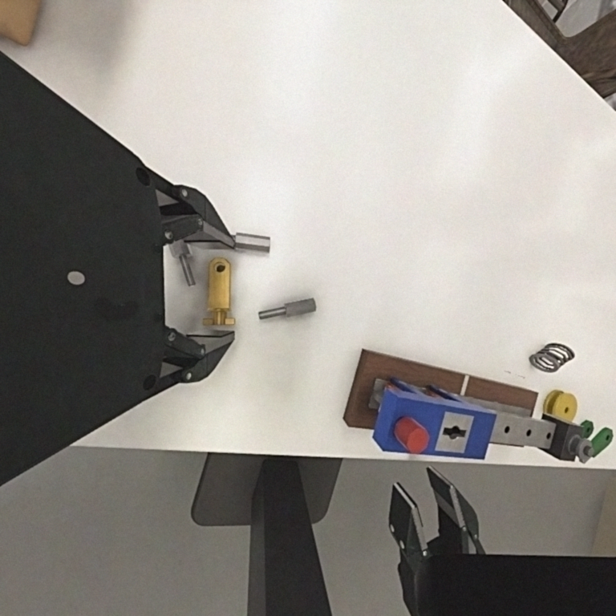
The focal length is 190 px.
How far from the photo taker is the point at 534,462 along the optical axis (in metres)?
0.311

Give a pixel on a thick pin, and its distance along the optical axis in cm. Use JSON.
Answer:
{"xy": [243, 241], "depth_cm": 16.5}

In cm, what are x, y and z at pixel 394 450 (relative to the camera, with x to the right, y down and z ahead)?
(6.8, 11.2, 14.7)

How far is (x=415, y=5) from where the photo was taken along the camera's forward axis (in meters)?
0.206

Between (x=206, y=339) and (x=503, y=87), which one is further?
(x=503, y=87)

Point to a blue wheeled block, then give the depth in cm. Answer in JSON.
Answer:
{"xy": [446, 419], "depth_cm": 15.8}

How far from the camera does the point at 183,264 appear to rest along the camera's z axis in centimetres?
15.8

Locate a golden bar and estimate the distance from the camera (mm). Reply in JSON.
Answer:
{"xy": [216, 306], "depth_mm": 163}

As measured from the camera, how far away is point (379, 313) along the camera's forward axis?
22.0 cm

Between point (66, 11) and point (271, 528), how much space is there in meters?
0.935

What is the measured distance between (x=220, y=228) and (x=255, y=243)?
41mm

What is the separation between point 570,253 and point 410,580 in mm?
487

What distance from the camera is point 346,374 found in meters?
0.214

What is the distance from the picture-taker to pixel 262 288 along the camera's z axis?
186 mm

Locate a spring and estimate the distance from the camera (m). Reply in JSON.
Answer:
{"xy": [555, 362], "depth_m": 0.263}

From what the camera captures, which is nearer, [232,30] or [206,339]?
[206,339]

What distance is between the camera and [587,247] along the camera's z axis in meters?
0.309

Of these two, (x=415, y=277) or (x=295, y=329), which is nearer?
(x=295, y=329)

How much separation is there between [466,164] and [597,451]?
0.511 m

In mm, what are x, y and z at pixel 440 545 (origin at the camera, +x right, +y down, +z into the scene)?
(142, 254, 201)

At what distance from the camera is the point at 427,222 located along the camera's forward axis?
228 millimetres
